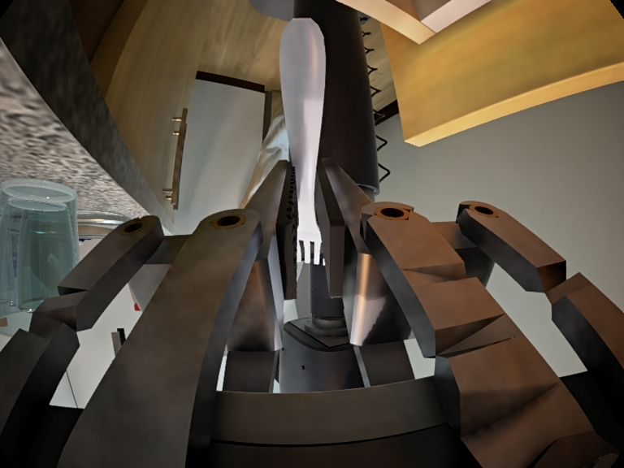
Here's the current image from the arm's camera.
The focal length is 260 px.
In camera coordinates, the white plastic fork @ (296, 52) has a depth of 2.5 inches.
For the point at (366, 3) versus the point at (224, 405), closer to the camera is the point at (224, 405).
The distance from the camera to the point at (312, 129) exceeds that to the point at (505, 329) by 2.6 inches.
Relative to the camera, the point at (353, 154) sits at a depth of 16.7 inches.
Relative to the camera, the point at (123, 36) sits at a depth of 3.7 inches.
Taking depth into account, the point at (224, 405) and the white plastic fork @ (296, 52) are 3.2 inches apart.
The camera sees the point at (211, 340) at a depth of 0.8 inches.
